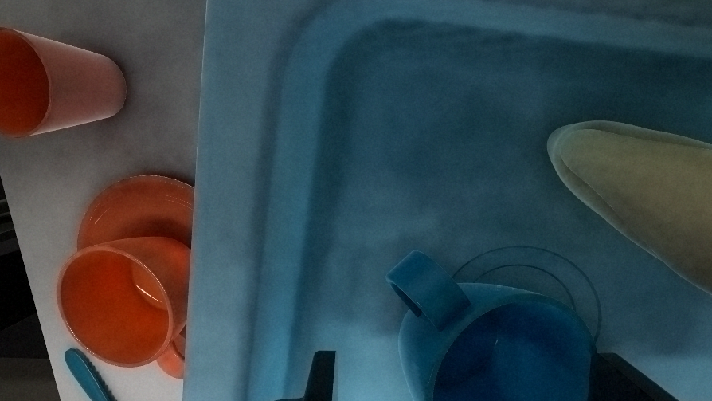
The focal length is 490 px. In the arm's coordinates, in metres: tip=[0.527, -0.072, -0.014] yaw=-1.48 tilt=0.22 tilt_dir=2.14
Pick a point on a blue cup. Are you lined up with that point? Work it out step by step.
Blue cup: at (501, 360)
Going straight down, the gripper lands at: (454, 333)
Offset right in the image ≈ 0.018 m
Offset up in the image ≈ -0.011 m
Image right, in the arm's axes = (cos(yaw), sin(yaw)) = (cos(-1.48), sin(-1.48)) = (0.091, -0.996)
Image up, in the arm's axes = (-sin(yaw), cos(yaw)) = (0.996, 0.091)
Move = offset right × image right + offset up × image up = 0.018 × (0.091, -0.996) + (-0.011) × (0.996, 0.091) = (-0.009, -0.019) m
Goal = tip + move = (0.527, -0.072) + (-0.009, -0.019) = (0.518, -0.091) m
Distance to move = √((-0.009)² + (-0.019)²) = 0.021 m
Lined up (within 0.02 m)? 0.021 ≥ 0.02, so no
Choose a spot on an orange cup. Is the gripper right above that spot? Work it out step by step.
Orange cup: at (24, 100)
Going straight down, the gripper lands at: (454, 333)
Offset right in the image ≈ -0.190 m
Offset up in the image ≈ 0.089 m
Image right, in the arm's axes = (cos(yaw), sin(yaw)) = (cos(-1.48), sin(-1.48)) = (0.091, -0.996)
Image up, in the arm's axes = (-sin(yaw), cos(yaw)) = (0.996, 0.091)
Move = offset right × image right + offset up × image up = -0.190 × (0.091, -0.996) + 0.089 × (0.996, 0.091) = (0.071, 0.197) m
Goal = tip + move = (0.527, -0.072) + (0.071, 0.197) = (0.598, 0.125) m
Distance to move = √(0.071² + 0.197²) = 0.209 m
Lined up (within 0.02 m)? 0.209 ≥ 0.02, so no
